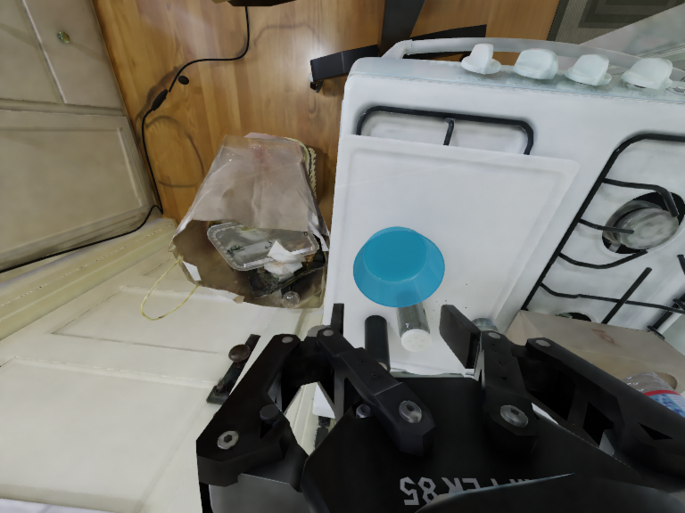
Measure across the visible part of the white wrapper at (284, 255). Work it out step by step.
Physical size ≈ 7.5 cm
Edges: (271, 248), (297, 262)
Size in the image = √((297 − 271)² + (262 − 248)²) = 30 px
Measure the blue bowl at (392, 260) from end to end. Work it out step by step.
Physical size ≈ 11.9 cm
Edges: (364, 243), (432, 294)
Size in the image = √((432 − 364)² + (294 − 243)²) = 85 px
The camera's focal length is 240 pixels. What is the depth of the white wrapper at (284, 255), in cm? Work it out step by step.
Depth = focal length × physical size / size in the image = 240 × 7.5 / 30 = 60.0 cm
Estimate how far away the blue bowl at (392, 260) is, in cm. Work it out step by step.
Depth = focal length × physical size / size in the image = 240 × 11.9 / 85 = 33.6 cm
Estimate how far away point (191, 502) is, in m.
0.373
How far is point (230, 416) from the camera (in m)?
0.070
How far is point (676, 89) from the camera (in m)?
0.316
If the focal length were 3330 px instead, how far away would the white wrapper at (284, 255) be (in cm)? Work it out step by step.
Depth = focal length × physical size / size in the image = 3330 × 7.5 / 30 = 832.5 cm
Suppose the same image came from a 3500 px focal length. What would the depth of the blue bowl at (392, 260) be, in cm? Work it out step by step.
Depth = focal length × physical size / size in the image = 3500 × 11.9 / 85 = 490.0 cm
